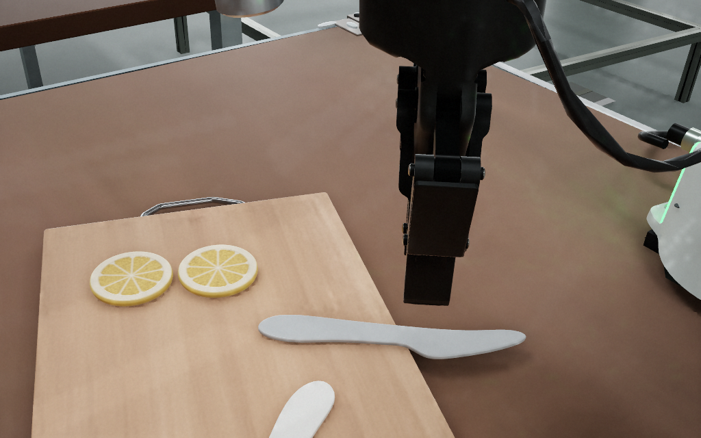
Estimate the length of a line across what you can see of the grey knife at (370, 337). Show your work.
Actual size ≈ 17.0 cm
Edges: (258, 329), (509, 347)
Apparent size = √((509 - 258)² + (347 - 329)²) = 252 px
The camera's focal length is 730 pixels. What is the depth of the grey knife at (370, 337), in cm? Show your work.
Distance from the camera = focal length · actual size / apparent size = 730 · 17.0 / 252 = 49.2 cm
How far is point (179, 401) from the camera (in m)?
0.446
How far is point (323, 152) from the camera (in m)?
0.743
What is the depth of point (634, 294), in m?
0.571
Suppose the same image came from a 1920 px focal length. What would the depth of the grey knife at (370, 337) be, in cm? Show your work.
Distance from the camera = focal length · actual size / apparent size = 1920 · 17.0 / 252 = 129.5 cm
